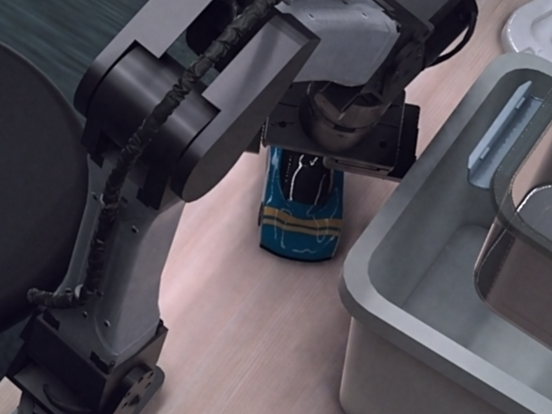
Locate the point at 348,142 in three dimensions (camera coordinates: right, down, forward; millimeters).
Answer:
(53, -47, 1846)

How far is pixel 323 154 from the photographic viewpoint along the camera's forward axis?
1.864 metres

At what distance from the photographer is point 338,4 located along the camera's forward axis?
1.620 m

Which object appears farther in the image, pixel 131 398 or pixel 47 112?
pixel 47 112

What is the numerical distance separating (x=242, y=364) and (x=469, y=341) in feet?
0.590

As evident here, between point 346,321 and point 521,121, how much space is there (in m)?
0.260

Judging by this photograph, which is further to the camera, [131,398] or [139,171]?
[131,398]

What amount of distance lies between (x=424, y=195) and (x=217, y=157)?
344 mm

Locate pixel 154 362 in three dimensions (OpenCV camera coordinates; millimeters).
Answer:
(-83, 107, 1738)

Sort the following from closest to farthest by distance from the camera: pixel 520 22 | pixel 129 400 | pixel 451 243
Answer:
pixel 129 400
pixel 451 243
pixel 520 22

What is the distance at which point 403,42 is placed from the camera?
1.699m

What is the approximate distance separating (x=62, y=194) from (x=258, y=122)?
0.662 m

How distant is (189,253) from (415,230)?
19.3cm

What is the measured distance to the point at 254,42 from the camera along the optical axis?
1.496 m

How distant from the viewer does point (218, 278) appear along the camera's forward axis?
6.343ft

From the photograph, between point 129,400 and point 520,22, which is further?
point 520,22

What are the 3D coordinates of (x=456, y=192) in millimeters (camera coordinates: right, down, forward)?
(137, -11, 1920)

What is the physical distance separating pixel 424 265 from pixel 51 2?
3.288 feet

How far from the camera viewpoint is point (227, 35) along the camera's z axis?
145.4 cm

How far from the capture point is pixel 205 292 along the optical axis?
1.923 meters

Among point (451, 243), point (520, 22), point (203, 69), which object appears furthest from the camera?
point (520, 22)

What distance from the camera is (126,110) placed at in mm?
1498

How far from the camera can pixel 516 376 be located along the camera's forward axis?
6.326 feet
